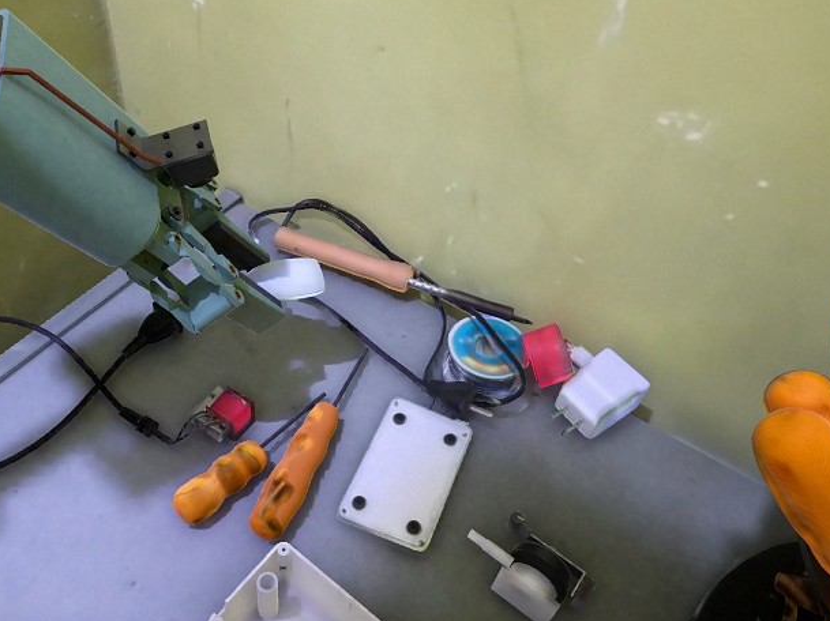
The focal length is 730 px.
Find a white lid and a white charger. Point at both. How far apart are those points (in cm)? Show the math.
White lid: pixel (415, 485), depth: about 44.9 cm
White charger: pixel (605, 390), depth: about 47.3 cm
Offset across the image: about 13.7 cm
Depth offset = 47.3 - 44.9 = 2.4 cm
Straight-line distance = sqrt(offset across the image^2 + depth offset^2) = sqrt(13.7^2 + 2.4^2) = 13.9 cm
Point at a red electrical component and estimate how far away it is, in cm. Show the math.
Position in the image: (232, 407)
Edge pixels: (206, 396), (243, 433)
Size in pixels = sqrt((243 - 206)^2 + (433 - 396)^2) = 52 px
Physical size: about 3.4 cm
Depth = focal length * physical size / size in pixels = 730 * 3.4 / 52 = 47.7 cm
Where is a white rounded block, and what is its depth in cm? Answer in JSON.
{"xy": [292, 279], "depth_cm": 44.9}
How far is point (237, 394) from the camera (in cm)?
47.4
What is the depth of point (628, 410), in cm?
48.6
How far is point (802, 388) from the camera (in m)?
0.221
